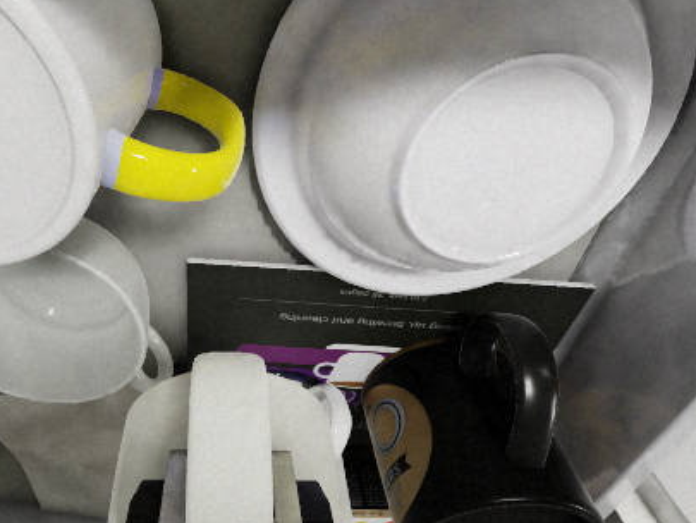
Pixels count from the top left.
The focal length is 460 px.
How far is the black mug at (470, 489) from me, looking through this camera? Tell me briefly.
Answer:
21 cm, roughly.
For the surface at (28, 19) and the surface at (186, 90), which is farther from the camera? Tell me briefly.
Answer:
The surface at (186, 90), I'd say.
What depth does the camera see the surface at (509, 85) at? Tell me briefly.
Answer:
15 cm from the camera.
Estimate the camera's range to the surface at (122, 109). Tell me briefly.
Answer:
Approximately 11 cm.
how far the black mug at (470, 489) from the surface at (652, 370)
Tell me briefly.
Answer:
Straight line: 10 cm.
